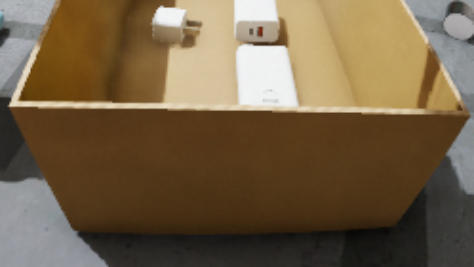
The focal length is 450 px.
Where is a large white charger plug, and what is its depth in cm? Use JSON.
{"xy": [252, 10], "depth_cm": 40.1}
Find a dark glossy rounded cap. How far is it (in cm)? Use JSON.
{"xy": [454, 21], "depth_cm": 40.0}
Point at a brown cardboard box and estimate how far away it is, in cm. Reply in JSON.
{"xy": [379, 86], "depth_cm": 29.7}
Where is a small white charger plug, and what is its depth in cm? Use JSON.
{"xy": [166, 27], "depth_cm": 40.0}
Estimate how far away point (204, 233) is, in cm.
27.6
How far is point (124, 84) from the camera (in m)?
0.38
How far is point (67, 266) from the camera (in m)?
0.27
